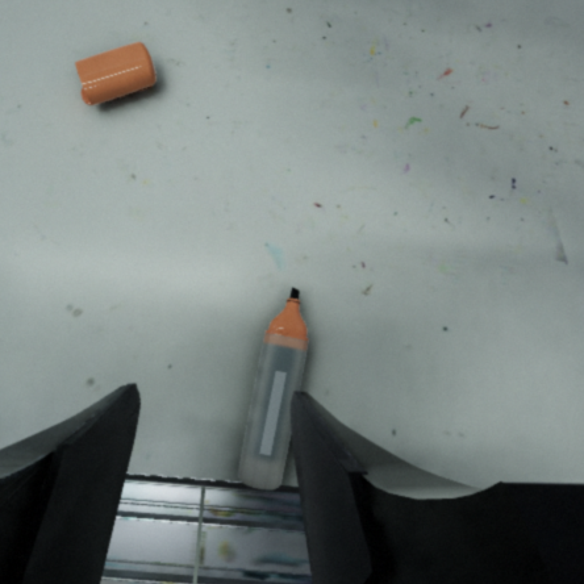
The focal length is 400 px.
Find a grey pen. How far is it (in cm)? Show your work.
Location: (261, 443)
Edge pixels: (257, 487), (296, 289)
Apparent size = √((296 − 257)² + (487 − 289)²) = 202 px
Physical size ≈ 10.3 cm
Distance = focal length × physical size ÷ apparent size = 400 × 10.3 ÷ 202 = 20.4 cm
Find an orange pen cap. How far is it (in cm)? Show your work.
Location: (116, 80)
Edge pixels: (81, 84), (152, 62)
Apparent size = √((152 − 81)² + (84 − 62)²) = 74 px
Physical size ≈ 4.1 cm
Distance = focal length × physical size ÷ apparent size = 400 × 4.1 ÷ 74 = 22.2 cm
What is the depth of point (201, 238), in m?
0.230
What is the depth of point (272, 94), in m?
0.242
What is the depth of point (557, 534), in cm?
3.3
